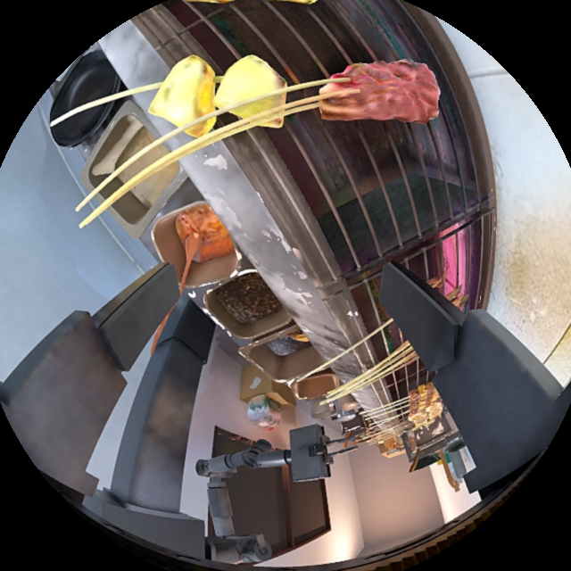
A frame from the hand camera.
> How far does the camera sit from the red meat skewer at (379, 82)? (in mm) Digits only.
71
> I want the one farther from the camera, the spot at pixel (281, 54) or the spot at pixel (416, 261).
spot at pixel (416, 261)
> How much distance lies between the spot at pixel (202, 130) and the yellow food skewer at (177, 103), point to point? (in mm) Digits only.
23
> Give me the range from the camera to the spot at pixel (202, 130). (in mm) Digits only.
93
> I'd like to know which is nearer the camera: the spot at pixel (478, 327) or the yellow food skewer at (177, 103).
spot at pixel (478, 327)
